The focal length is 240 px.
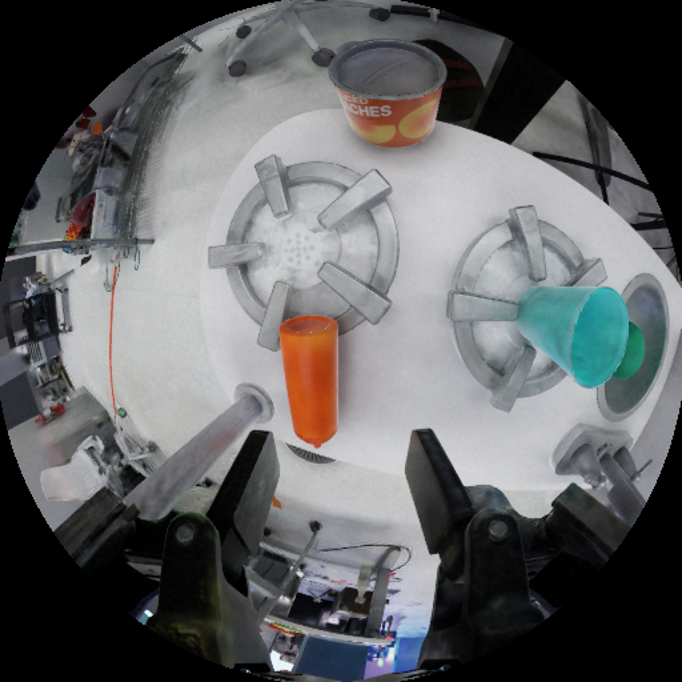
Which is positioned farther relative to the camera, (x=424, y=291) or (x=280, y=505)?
(x=280, y=505)

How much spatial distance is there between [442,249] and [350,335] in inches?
3.47

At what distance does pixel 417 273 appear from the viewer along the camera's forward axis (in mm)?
149

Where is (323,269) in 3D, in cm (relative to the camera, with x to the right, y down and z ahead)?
(-1.1, -4.3, 13.8)

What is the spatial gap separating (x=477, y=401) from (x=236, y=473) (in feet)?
0.576

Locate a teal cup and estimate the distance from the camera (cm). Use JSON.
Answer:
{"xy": [564, 313], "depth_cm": 7.3}

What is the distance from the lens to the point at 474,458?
17.7 centimetres

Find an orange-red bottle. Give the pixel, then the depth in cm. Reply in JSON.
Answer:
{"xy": [304, 386], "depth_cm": 14.0}

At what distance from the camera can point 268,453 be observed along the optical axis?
0.067m

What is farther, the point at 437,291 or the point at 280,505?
the point at 280,505

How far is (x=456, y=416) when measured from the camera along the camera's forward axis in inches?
6.69

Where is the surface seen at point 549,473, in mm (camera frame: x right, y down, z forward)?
(232, 148, 163)

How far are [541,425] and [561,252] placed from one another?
150mm

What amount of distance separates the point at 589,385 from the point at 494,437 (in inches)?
4.65

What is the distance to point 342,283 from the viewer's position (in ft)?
0.450

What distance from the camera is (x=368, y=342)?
0.557 feet

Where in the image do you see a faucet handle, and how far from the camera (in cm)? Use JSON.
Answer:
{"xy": [580, 460], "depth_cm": 12.3}

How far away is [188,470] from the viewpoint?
0.367 ft

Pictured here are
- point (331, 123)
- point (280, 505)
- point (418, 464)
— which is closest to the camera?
point (418, 464)

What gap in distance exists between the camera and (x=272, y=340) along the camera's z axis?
15.7 centimetres
